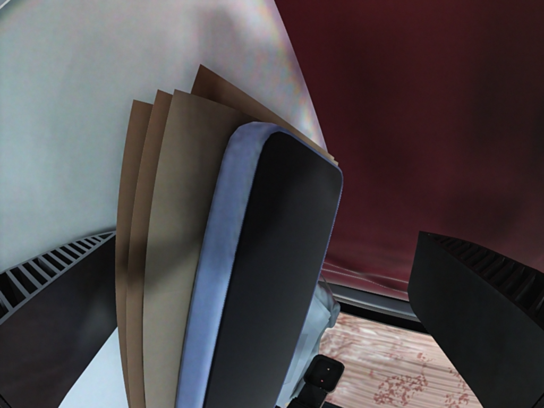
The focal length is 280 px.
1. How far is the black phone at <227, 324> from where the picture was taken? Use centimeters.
7.5
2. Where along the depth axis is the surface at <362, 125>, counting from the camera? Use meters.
0.451
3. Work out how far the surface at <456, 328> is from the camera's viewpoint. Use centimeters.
5.6
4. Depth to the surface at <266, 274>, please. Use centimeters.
8.8
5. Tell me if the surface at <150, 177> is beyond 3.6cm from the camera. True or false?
true
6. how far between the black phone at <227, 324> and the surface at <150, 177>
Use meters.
0.047
